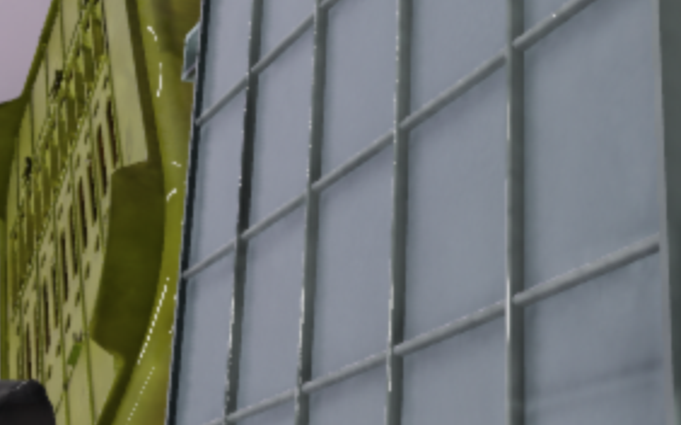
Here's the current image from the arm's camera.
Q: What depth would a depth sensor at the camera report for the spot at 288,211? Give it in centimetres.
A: 37.4
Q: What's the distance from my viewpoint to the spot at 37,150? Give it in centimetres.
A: 78.6
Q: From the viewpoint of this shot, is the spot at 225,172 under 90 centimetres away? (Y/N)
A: Y
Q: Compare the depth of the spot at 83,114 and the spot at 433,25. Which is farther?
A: spot at 83,114
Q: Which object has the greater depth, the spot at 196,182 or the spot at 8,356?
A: spot at 8,356
